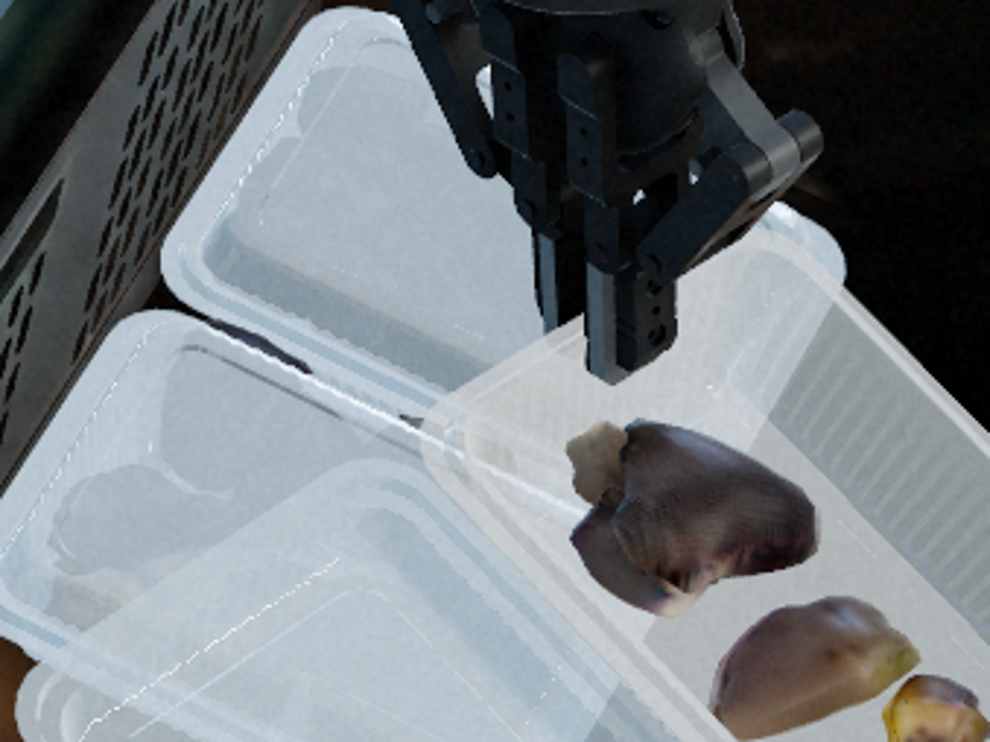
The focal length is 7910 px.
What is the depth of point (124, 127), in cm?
211.8
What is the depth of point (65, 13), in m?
2.072
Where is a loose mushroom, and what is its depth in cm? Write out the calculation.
Location: (670, 530)
Opposite edges: (575, 523), (817, 508)
Size in pixels = sqrt((817 - 575)^2 + (523 - 508)^2) = 242 px
Actual size: about 6.0 cm
Distance = focal length * actual size / size in pixels = 7910 * 6.0 / 242 = 196.1 cm
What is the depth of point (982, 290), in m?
2.282
